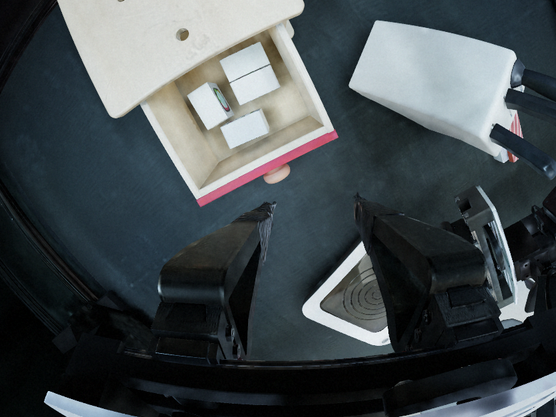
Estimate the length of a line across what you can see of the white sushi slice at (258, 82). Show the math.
Actual size ≈ 3.7 cm
Endpoints: (234, 94), (275, 75)
Size in the image = √((275 - 234)² + (94 - 75)²) = 45 px
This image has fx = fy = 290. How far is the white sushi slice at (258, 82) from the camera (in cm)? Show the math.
Depth = focal length × actual size / size in the image = 290 × 3.7 / 45 = 23.8 cm
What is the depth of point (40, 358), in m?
0.335
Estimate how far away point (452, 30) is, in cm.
24.6
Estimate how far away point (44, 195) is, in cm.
29.2
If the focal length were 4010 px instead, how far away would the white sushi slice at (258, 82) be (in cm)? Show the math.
Depth = focal length × actual size / size in the image = 4010 × 3.7 / 45 = 329.7 cm
